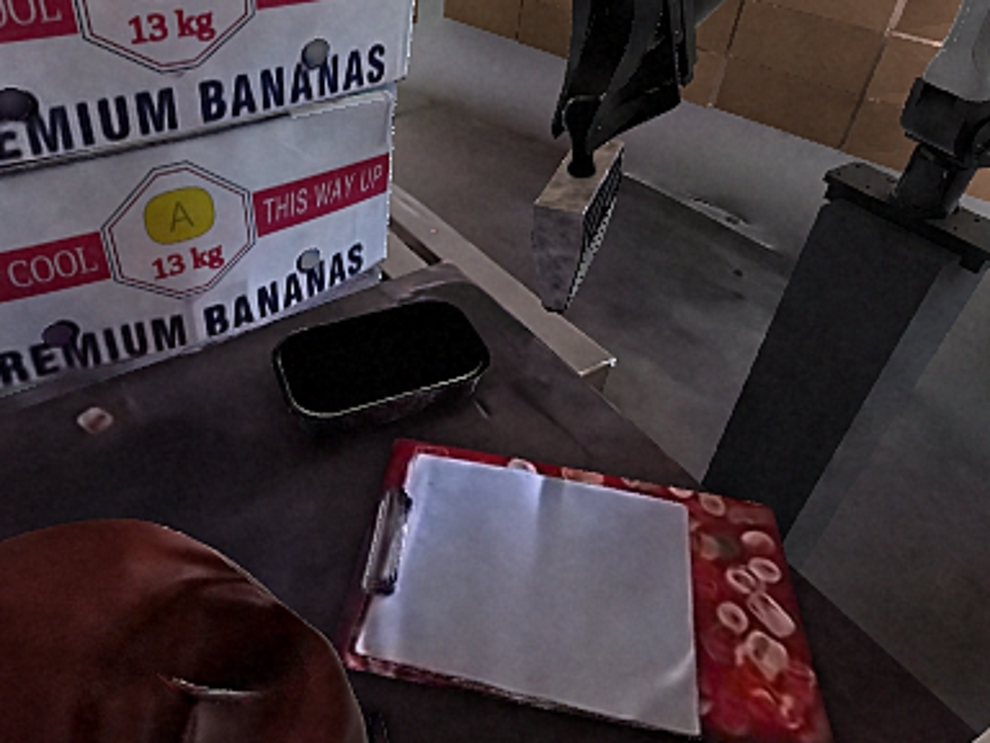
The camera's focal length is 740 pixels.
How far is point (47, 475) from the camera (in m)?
0.698
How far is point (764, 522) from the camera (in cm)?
65.6
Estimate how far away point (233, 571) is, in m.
0.427
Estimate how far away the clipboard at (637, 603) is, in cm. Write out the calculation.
True size ≈ 35.5 cm
Edge pixels: (361, 548), (806, 637)
Size in pixels = √((806 - 361)² + (637 - 548)²) = 454 px
Distance from the camera = focal length · true size / size in pixels = 740 · 35.5 / 454 = 57.9 cm
